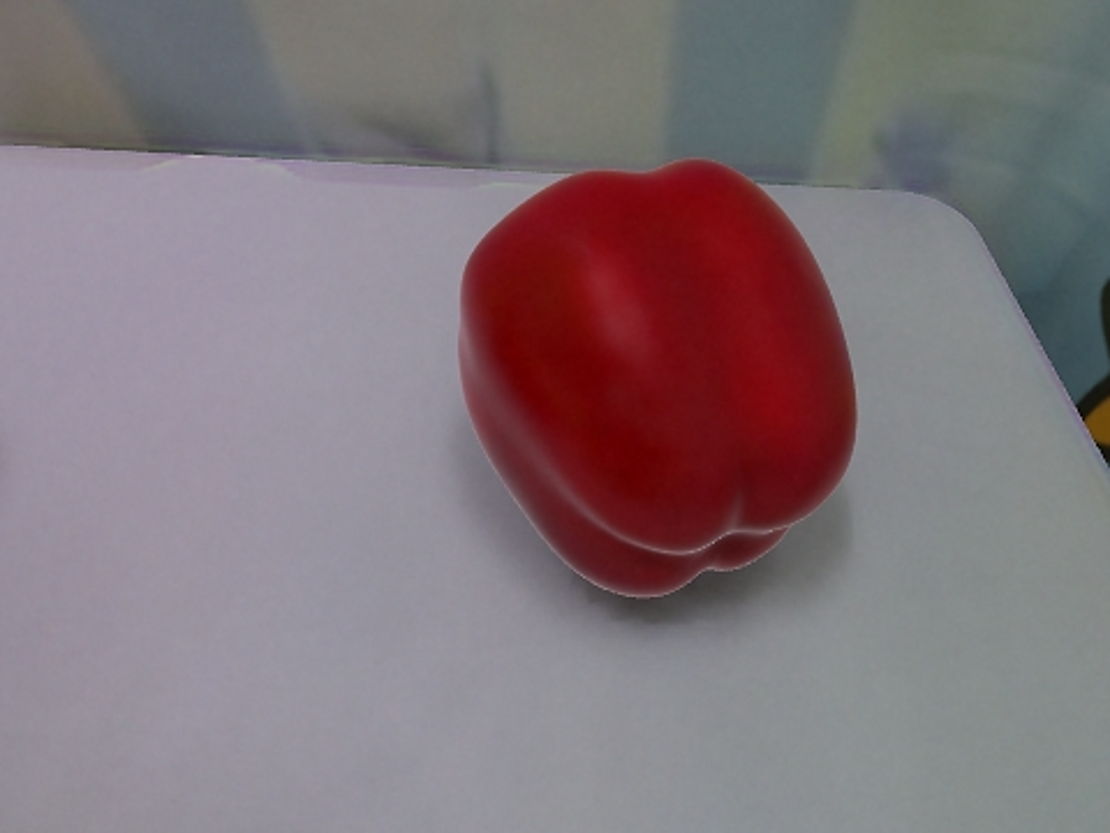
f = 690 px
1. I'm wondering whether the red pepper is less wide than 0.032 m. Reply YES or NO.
NO
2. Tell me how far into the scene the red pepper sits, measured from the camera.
about 0.114 m
